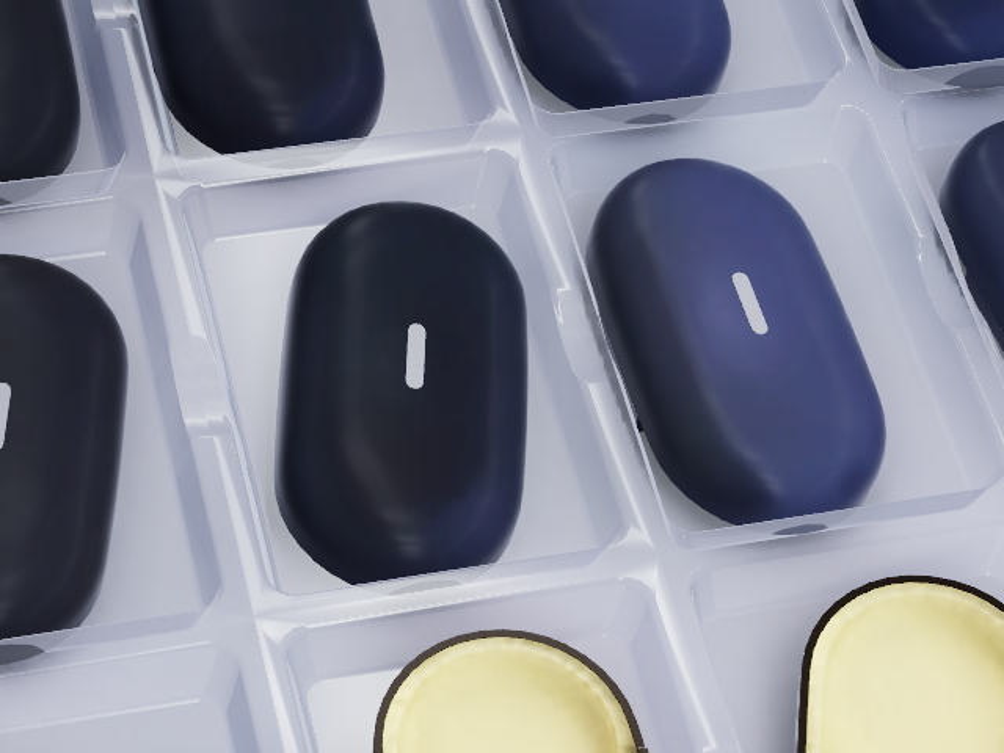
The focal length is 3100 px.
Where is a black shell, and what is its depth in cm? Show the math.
Position in the image: (366, 386)
Edge pixels: (277, 389), (528, 398)
Span in the image = sqrt((528 - 277)**2 + (398 - 389)**2) = 251 px
Actual span ~ 4.6 cm
Depth = focal length * actual span / span in the image = 3100 * 4.6 / 251 = 56.8 cm
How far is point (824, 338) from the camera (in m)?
0.576
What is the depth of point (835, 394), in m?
0.568
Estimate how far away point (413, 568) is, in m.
0.543
